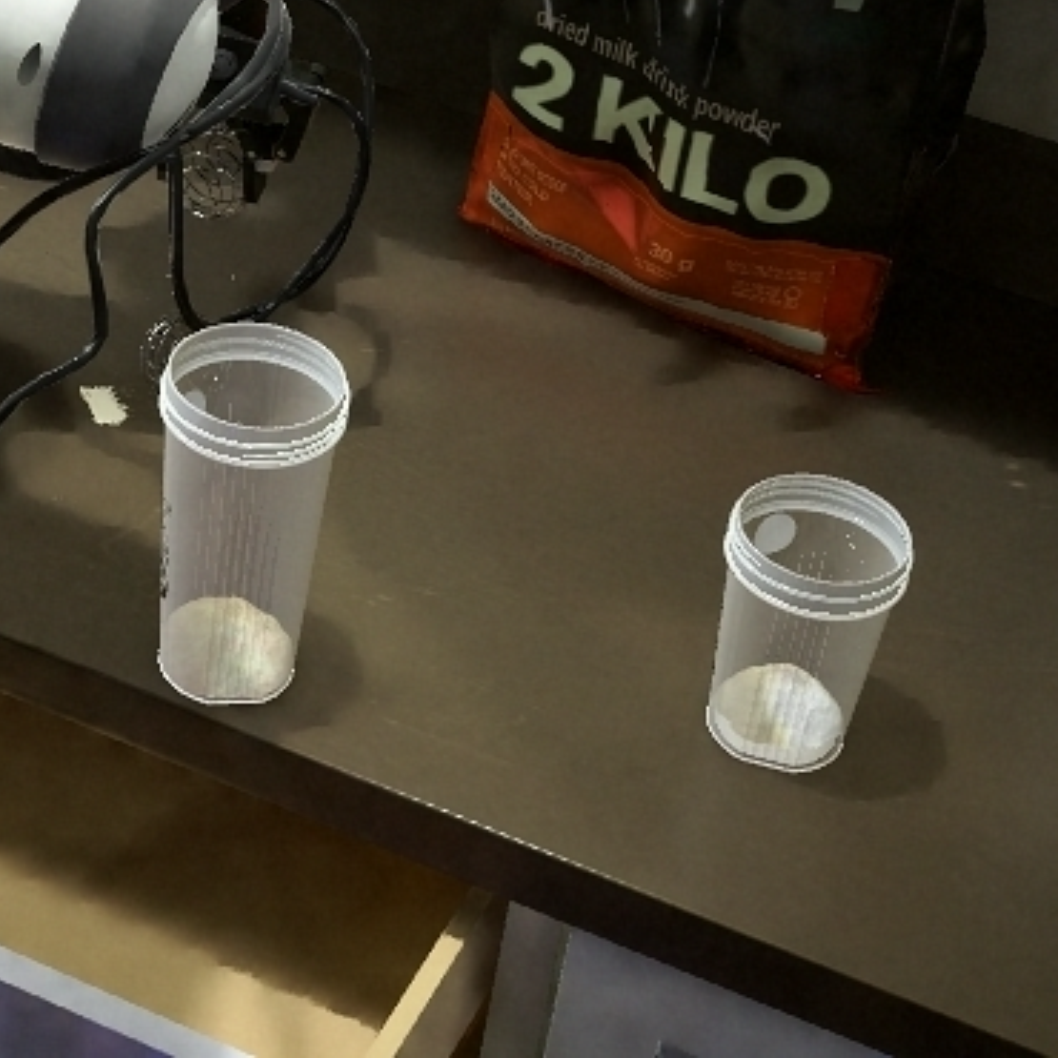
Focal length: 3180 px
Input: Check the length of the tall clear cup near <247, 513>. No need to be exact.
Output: approximately 0.2m
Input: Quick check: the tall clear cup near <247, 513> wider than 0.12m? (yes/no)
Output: no
